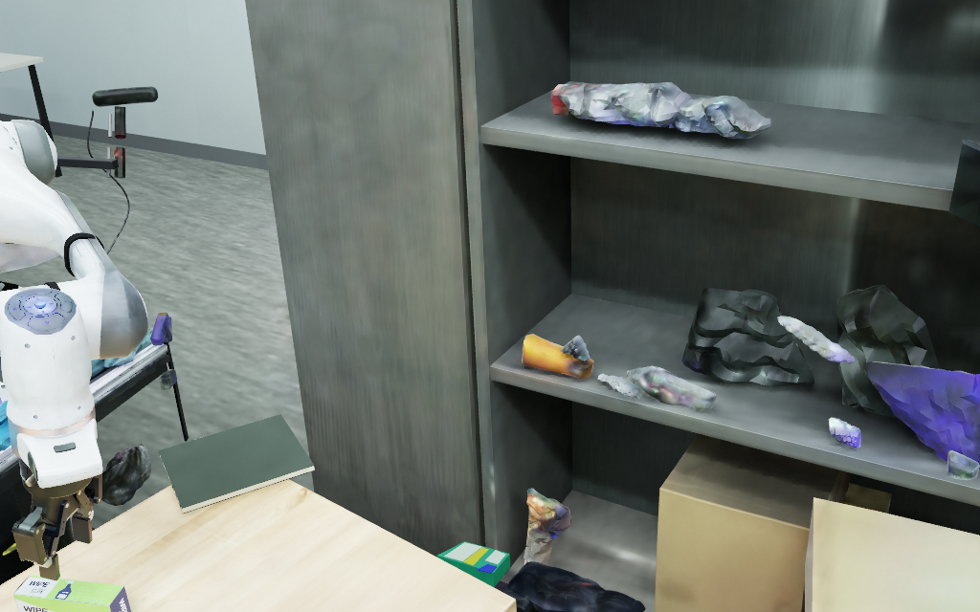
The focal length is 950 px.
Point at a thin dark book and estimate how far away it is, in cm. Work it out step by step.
Pixel: (224, 470)
Endpoints: (170, 482), (297, 440)
Size in pixels = √((297 - 170)² + (482 - 440)²) = 134 px
True size ≈ 19.9 cm
Depth = focal length × true size / size in pixels = 950 × 19.9 / 134 = 141.1 cm
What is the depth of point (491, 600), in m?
1.195
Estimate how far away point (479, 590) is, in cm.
121.1
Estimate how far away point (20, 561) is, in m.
2.088
